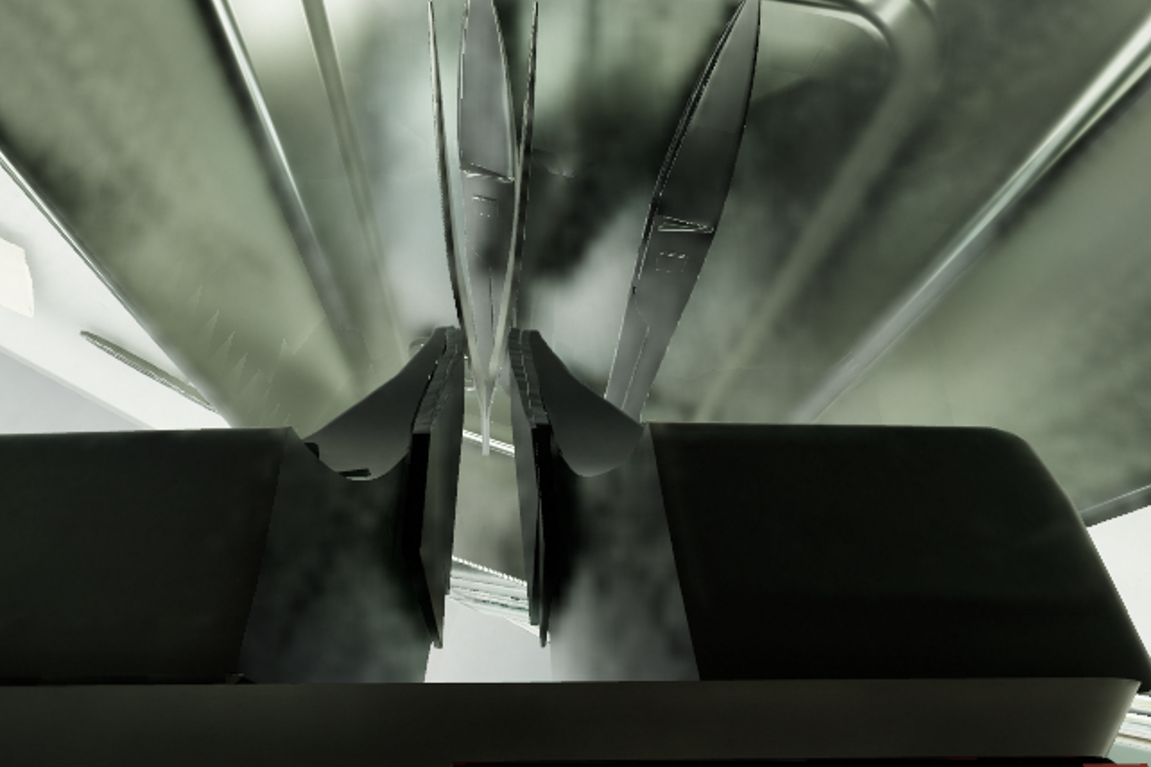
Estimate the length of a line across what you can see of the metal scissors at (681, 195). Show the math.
Actual size: about 1.2 cm
Edge pixels: (654, 186), (723, 209)
Size in the image = sqrt((723 - 654)^2 + (209 - 186)^2) = 73 px
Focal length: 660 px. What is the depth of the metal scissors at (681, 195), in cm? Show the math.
Distance from the camera = focal length * actual size / size in the image = 660 * 1.2 / 73 = 10.8 cm
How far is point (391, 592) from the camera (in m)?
0.077
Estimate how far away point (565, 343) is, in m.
0.166
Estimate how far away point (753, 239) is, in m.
0.116
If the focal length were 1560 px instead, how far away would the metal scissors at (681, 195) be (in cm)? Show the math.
Distance from the camera = focal length * actual size / size in the image = 1560 * 1.2 / 73 = 25.6 cm
